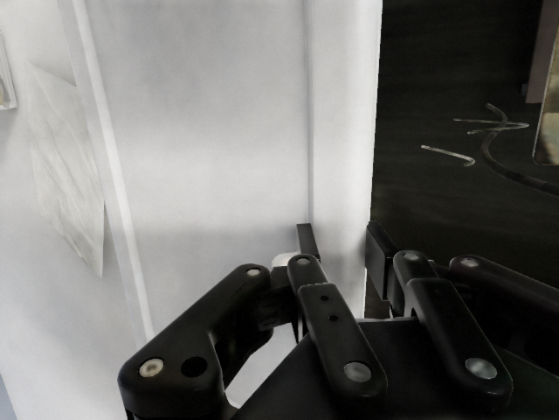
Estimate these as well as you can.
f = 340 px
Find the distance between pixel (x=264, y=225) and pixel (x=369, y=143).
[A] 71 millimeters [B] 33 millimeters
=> [A]
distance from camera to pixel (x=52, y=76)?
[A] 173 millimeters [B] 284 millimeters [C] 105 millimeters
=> [B]
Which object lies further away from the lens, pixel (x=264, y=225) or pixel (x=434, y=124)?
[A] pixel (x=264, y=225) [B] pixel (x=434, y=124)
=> [B]
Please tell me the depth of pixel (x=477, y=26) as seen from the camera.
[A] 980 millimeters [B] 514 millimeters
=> [A]
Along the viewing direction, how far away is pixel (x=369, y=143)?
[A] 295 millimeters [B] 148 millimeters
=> [B]
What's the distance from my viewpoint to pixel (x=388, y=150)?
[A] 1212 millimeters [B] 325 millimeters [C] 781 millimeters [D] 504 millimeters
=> [A]
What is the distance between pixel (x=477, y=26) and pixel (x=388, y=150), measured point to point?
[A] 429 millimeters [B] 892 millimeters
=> [A]
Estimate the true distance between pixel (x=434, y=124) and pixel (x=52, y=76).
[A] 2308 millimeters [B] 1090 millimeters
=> [B]
